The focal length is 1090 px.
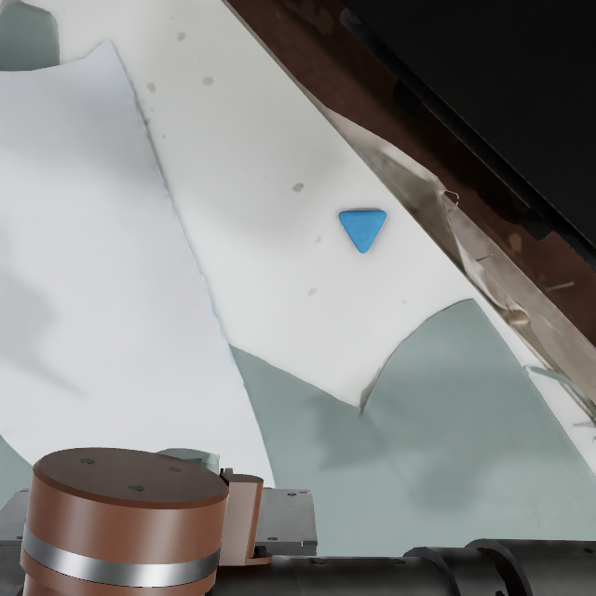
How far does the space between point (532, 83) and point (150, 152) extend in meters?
0.629

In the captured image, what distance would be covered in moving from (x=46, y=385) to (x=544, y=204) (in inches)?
30.11

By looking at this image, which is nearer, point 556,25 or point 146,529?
point 146,529

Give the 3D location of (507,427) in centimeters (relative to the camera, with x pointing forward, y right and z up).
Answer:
(74.8, 14.3, -8.9)

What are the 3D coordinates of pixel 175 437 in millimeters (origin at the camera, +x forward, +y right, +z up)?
(764, -86, -97)

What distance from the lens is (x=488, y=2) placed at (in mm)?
1279

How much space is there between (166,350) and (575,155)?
26.23 inches

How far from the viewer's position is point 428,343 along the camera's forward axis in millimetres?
758

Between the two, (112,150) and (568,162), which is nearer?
(112,150)

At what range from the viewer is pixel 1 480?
772mm

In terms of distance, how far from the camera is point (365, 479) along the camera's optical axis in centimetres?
75.3

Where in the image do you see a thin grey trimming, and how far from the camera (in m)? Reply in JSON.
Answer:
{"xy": [533, 372], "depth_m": 0.750}

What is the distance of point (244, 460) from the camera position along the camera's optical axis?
29.88 inches

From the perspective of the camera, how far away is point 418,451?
0.752 meters

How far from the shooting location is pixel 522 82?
4.157ft

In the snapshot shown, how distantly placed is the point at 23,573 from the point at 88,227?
36.7 cm

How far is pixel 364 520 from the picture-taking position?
750 millimetres

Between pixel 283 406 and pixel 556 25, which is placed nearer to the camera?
pixel 283 406
